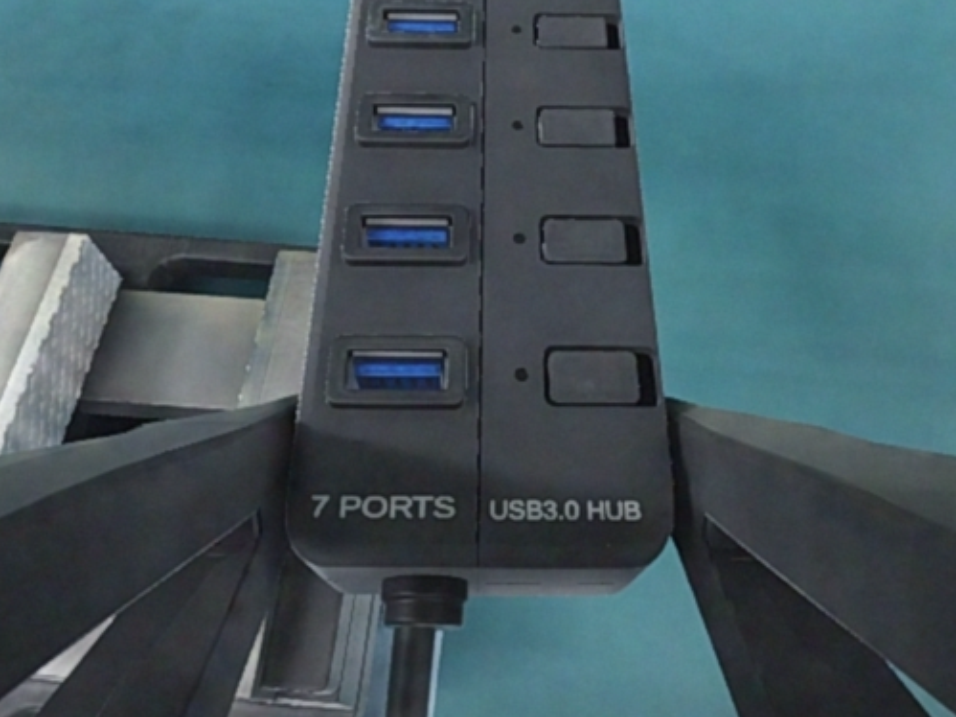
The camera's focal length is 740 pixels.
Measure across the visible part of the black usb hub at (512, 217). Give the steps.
Real size: about 4.6 cm
Edges: (324, 217), (645, 217)
Apparent size = 645 - 324 = 321 px
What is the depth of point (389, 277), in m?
0.100
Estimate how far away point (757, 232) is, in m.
0.255
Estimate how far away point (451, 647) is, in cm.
19.6
